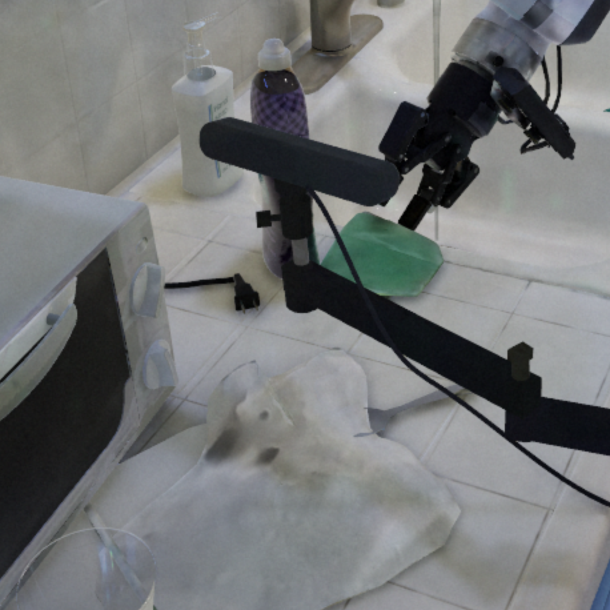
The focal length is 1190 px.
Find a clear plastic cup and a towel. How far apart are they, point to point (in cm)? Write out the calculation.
Clear plastic cup: pixel (113, 570), depth ≈ 78.2 cm
Towel: pixel (300, 518), depth ≈ 89.6 cm
Gap across the image ≈ 11.8 cm
Depth gap = 89.6 - 78.2 = 11.4 cm
Straight-line distance = sqrt(gap across the image^2 + depth gap^2) = sqrt(11.8^2 + 11.4^2) = 16.4 cm
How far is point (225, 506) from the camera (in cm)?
90.8
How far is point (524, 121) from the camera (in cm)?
125.5
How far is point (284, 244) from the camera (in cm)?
114.7
